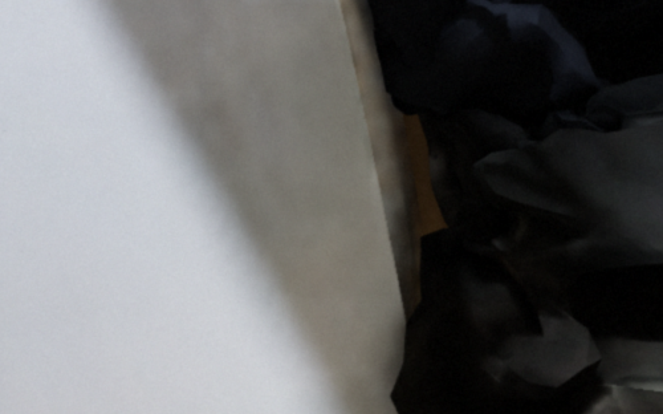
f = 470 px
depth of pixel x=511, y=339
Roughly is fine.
Around 17 centimeters.

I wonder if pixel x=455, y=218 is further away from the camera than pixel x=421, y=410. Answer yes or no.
Yes.

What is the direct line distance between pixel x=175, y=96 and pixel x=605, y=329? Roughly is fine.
Around 21 centimeters.

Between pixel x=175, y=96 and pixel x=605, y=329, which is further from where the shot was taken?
Pixel x=175, y=96.

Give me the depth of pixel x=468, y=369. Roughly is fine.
Around 18 centimeters.

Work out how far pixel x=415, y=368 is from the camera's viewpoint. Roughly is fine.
Around 19 centimeters.

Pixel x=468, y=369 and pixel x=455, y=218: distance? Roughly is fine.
Around 14 centimeters.

